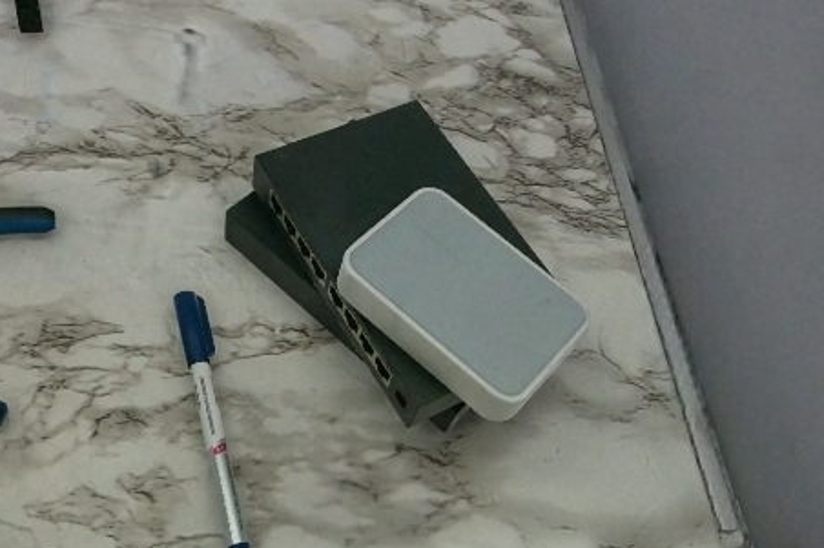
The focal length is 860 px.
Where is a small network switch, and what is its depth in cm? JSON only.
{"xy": [507, 350], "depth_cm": 37.8}
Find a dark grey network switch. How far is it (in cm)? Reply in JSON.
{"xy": [243, 219], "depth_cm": 45.0}
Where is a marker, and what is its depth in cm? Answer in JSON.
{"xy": [225, 474], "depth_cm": 40.0}
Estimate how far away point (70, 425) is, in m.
0.411
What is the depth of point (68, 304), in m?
0.442
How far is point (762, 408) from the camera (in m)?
0.479
